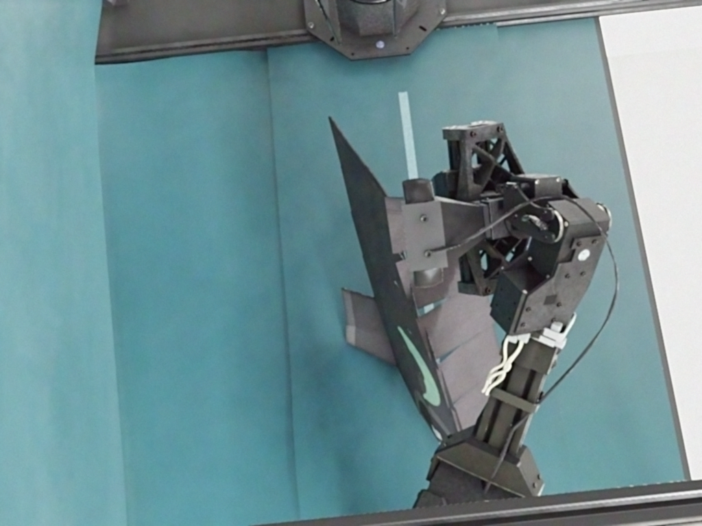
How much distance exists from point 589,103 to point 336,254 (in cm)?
42.1

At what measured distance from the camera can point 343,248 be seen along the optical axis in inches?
76.04

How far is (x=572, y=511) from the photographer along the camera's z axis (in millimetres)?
727

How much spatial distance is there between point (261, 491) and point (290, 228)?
37.2 centimetres

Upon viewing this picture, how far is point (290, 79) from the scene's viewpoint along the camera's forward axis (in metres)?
2.053

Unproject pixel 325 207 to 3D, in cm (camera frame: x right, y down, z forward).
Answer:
(-3.4, -7.6, 196.0)

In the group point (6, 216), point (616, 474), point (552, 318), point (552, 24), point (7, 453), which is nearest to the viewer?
point (552, 318)

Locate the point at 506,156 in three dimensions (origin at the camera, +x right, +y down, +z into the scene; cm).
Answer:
(13.7, -9.4, 126.1)

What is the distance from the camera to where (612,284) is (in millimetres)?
1885

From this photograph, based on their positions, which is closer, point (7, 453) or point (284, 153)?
point (7, 453)

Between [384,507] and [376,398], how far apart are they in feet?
0.474

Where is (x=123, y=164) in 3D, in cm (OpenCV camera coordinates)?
(-32.0, -14.0, 200.8)

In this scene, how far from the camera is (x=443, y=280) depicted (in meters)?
1.454

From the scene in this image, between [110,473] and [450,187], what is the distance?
72.8 cm

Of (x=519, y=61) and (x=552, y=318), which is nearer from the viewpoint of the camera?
(x=552, y=318)

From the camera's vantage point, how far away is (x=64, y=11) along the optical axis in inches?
74.45

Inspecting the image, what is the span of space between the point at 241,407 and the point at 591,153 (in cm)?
59.8

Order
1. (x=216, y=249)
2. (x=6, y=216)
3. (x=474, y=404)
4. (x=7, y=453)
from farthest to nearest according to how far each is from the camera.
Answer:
1. (x=216, y=249)
2. (x=474, y=404)
3. (x=6, y=216)
4. (x=7, y=453)

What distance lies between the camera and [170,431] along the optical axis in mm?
1834

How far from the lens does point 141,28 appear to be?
211.0cm

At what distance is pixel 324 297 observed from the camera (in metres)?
1.902

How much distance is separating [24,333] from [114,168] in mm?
549
